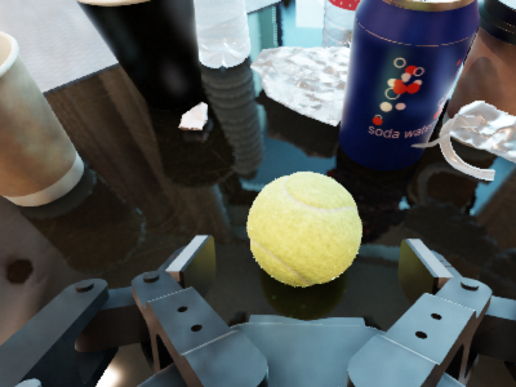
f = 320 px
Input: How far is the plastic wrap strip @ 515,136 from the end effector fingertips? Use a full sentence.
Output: From the end effector fingertips to the plastic wrap strip @ 515,136 it is 0.134 m.
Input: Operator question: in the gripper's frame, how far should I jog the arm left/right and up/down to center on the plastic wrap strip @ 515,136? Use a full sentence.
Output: The gripper should go 0.115 m to the right and 0.052 m up.
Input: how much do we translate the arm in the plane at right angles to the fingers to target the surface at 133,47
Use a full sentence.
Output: Aligning the claw with the surface at 133,47 in the gripper frame takes 0.128 m to the left and 0.111 m up.
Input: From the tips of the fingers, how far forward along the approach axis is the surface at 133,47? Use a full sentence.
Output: Only counting the approach direction, the surface at 133,47 is forward of the fingertip plane by 0.109 m.
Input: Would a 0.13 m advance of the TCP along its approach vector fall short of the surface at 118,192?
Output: no
